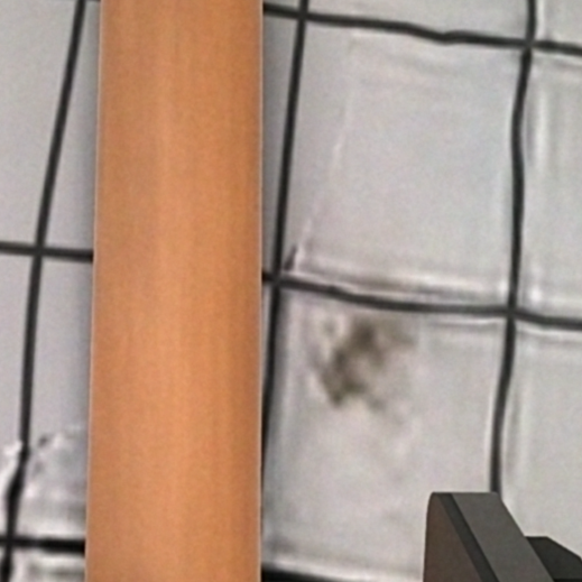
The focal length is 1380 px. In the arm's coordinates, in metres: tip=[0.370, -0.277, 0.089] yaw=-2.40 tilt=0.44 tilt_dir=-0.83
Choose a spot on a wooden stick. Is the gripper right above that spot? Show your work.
Wooden stick: pixel (209, 27)
Spot straight below the gripper: (167, 574)
Error right in the image ≈ 0.006 m
Error up in the image ≈ 0.082 m
Image right, in the arm's axes = (cos(yaw), sin(yaw)) = (cos(-2.40), sin(-2.40)) = (-0.737, -0.675)
Image up, in the arm's axes = (-sin(yaw), cos(yaw)) = (0.675, -0.737)
Move = error right · image right + error up · image up = 0.006 · (-0.737, -0.675) + 0.082 · (0.675, -0.737) = (0.051, -0.064) m
Target = tip + move = (0.370, -0.277) + (0.051, -0.064) = (0.421, -0.341) m
Distance to move = √(0.051² + (-0.064)²) = 0.082 m
Lined up (within 0.02 m)? 0.082 ≥ 0.02, so no
